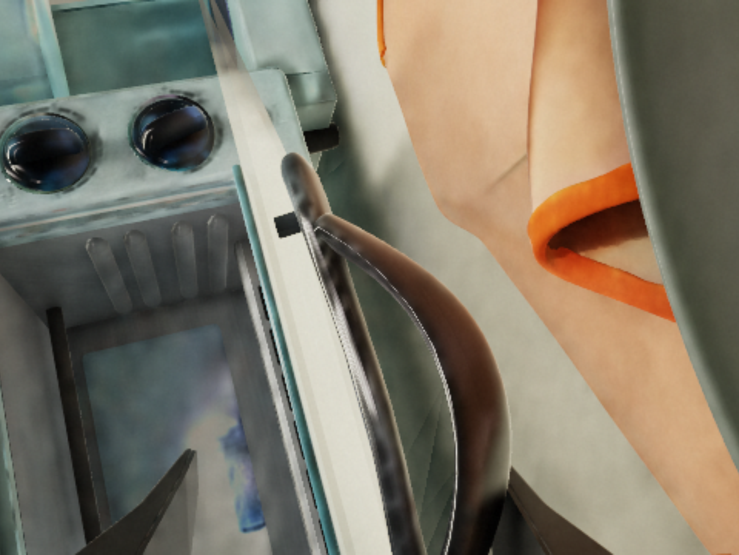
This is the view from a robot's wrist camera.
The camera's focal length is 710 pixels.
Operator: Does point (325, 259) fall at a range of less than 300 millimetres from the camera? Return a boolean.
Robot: true
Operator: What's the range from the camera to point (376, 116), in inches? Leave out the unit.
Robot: 12.6
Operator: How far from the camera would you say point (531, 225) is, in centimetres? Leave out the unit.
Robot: 12.9
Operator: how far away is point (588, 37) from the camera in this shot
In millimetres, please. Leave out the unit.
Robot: 114
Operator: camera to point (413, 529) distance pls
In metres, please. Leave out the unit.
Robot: 0.151
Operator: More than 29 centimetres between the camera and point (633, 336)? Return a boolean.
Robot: false
